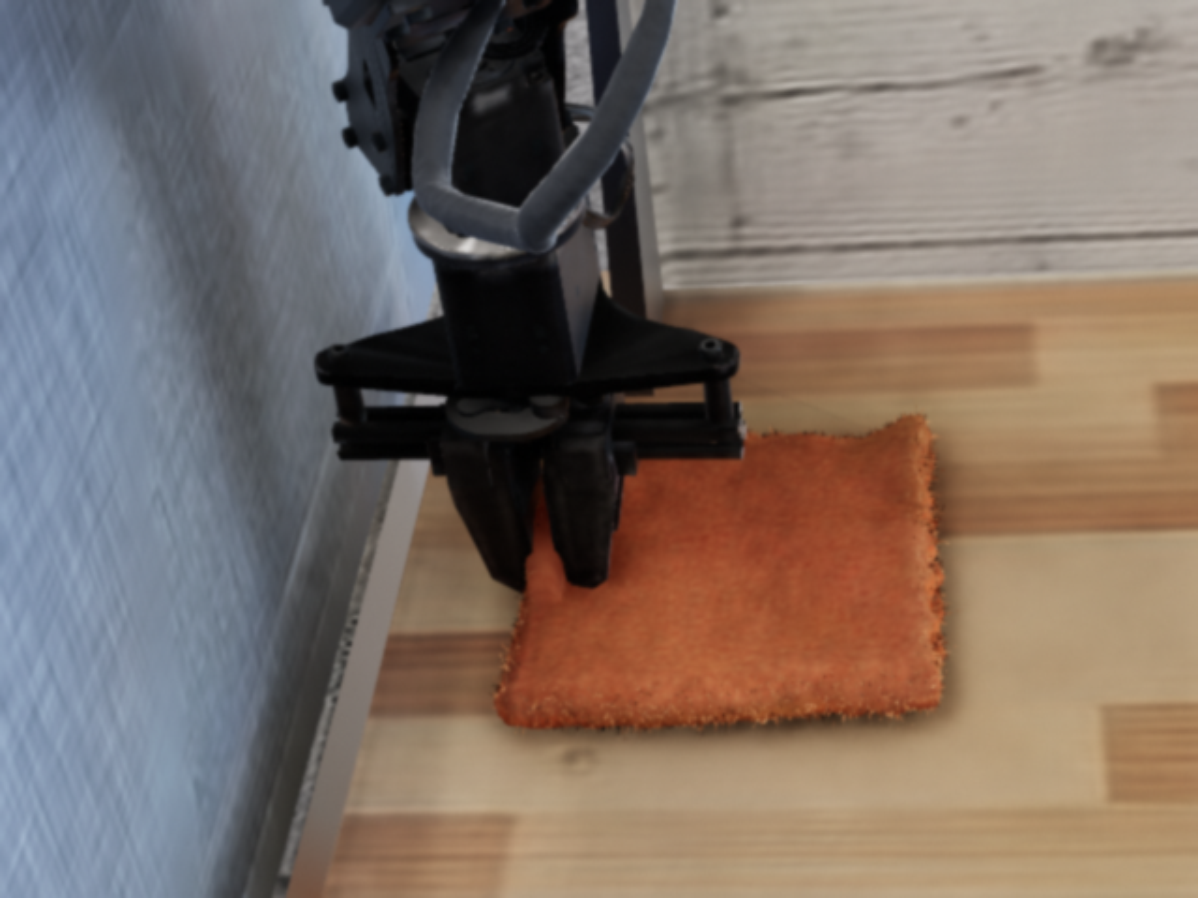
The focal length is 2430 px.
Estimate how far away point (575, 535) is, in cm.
58.9
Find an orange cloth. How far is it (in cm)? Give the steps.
Position in the image: (729, 573)
Edge pixels: (526, 587), (943, 562)
Apparent span = √((943 - 526)² + (587 - 562)²) = 418 px
Physical span ≈ 10.2 cm
Distance = focal length × physical span / apparent span = 2430 × 10.2 / 418 = 59.3 cm
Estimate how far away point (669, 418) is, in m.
0.58
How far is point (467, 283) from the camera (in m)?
0.55
